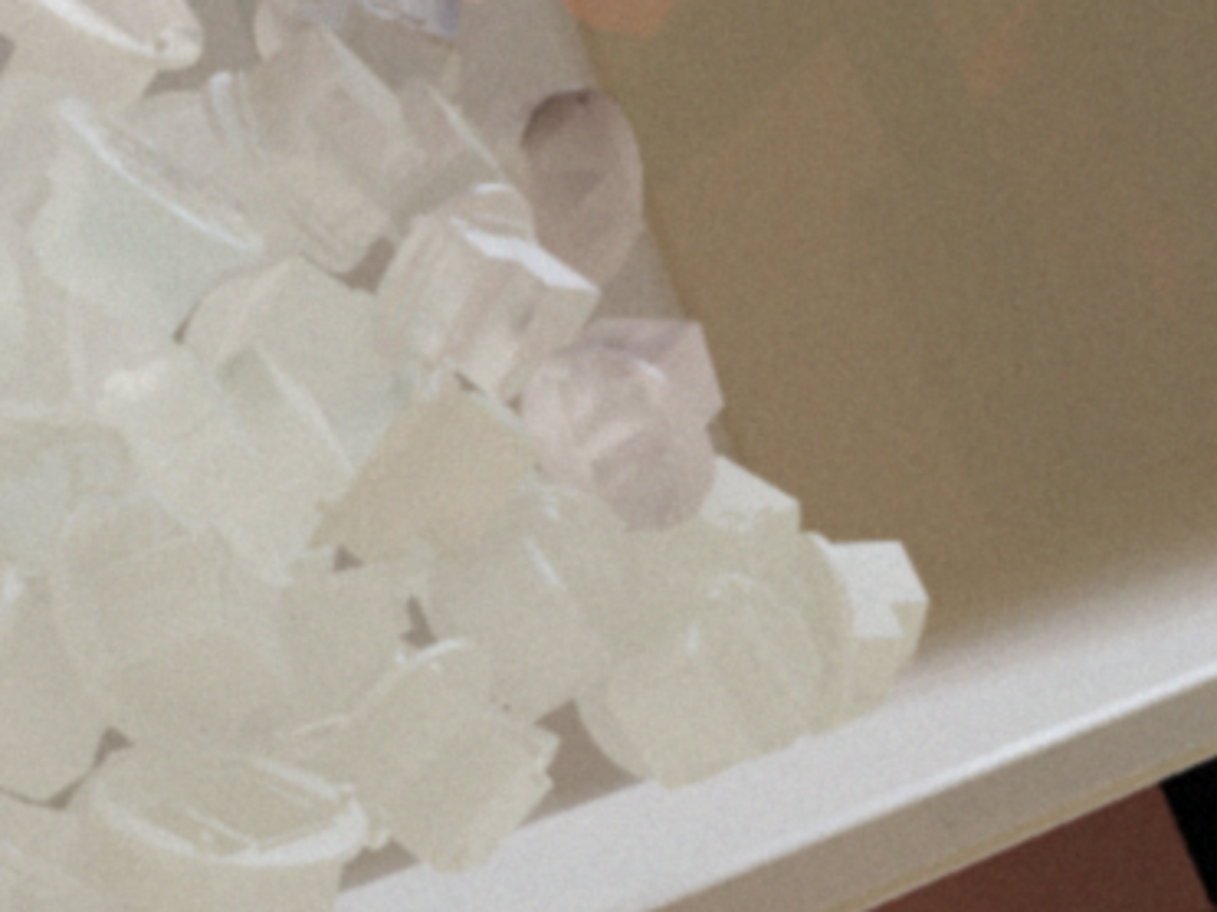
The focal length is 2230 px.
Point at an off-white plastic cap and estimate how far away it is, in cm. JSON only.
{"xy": [188, 870], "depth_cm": 23.2}
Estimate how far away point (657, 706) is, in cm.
29.6
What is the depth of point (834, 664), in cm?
31.1
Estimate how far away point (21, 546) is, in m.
0.258
